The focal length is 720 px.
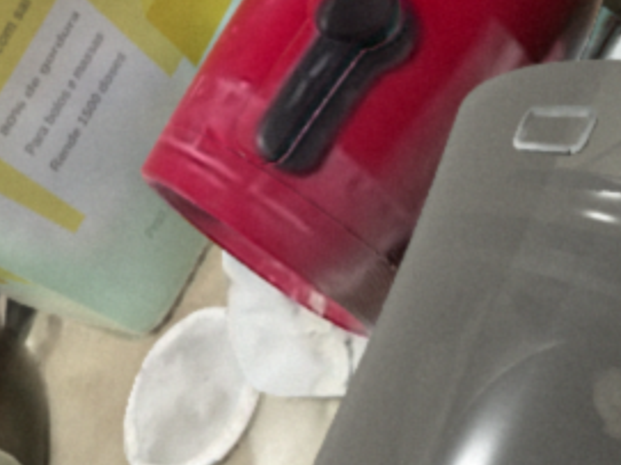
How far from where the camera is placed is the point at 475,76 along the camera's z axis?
235 mm

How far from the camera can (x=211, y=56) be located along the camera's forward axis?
0.253m

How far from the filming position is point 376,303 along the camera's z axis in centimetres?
23.8

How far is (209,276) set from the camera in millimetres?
385

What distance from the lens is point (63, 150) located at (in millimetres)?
335

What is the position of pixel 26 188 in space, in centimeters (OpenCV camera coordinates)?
(-12.8, -1.8, 32.7)

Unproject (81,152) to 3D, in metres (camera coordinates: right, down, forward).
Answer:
(-0.107, -0.036, 0.341)

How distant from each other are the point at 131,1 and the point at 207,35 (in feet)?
0.147

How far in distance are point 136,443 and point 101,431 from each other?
45 millimetres

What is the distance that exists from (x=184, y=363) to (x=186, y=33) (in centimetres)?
16.2

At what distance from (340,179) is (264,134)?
26mm

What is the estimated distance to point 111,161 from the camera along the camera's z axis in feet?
1.152

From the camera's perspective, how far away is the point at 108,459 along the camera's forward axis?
1.168 feet

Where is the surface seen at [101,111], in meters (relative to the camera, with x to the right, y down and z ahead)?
(-0.098, -0.055, 0.345)

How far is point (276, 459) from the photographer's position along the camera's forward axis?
0.284m

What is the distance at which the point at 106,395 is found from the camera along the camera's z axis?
1.276ft
